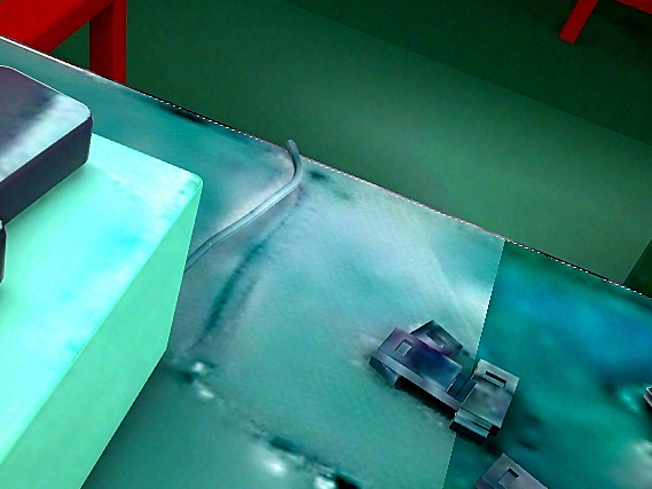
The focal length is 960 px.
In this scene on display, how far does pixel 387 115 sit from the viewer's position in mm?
1954

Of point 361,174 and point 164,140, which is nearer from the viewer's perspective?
point 164,140

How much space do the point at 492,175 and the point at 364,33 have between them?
0.517m

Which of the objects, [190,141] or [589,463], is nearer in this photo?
[589,463]

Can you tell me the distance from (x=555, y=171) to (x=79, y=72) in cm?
156.1

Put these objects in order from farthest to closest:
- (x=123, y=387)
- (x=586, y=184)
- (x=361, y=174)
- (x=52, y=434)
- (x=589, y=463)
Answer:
(x=586, y=184) > (x=361, y=174) > (x=589, y=463) > (x=123, y=387) > (x=52, y=434)

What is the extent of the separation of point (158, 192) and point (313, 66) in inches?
68.67

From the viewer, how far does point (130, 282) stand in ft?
0.926

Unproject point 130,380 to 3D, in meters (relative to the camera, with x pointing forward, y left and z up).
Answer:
(0.336, 0.069, -0.048)

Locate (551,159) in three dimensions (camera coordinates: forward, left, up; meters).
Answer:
(1.990, -0.468, 0.176)

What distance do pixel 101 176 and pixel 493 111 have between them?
183.6 centimetres

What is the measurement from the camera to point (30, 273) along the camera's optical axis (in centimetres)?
27.3

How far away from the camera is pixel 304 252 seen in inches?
18.01

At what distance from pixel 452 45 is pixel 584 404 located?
191.6 cm

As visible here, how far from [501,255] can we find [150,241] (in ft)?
0.809

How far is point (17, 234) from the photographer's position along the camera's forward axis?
0.283m

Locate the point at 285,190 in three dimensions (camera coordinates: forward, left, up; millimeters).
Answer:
(475, 20, 27)

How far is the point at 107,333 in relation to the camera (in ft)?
0.912

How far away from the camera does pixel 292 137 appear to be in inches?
71.12

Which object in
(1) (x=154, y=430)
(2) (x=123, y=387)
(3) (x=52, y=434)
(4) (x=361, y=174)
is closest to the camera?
(3) (x=52, y=434)

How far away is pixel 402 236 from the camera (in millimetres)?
486

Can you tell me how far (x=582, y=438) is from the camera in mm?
414

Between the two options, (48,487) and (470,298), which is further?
(470,298)
